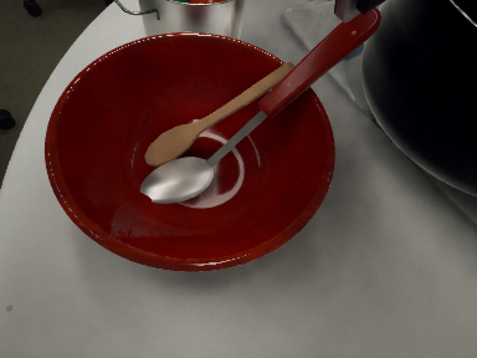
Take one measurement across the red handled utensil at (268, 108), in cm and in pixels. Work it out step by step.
Real size ≈ 18.4 cm
Endpoints: (151, 202), (381, 20)
Size in pixels = √((381 - 151)² + (202 - 20)²) = 293 px
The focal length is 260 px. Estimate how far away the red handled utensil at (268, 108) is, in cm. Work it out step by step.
Distance from the camera = focal length · real size / size in pixels = 260 · 18.4 / 293 = 16.3 cm
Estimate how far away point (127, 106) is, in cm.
18.8
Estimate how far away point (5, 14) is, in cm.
120.7
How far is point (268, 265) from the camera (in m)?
0.18
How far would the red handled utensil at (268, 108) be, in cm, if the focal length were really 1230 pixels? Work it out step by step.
Distance from the camera = focal length · real size / size in pixels = 1230 · 18.4 / 293 = 77.2 cm
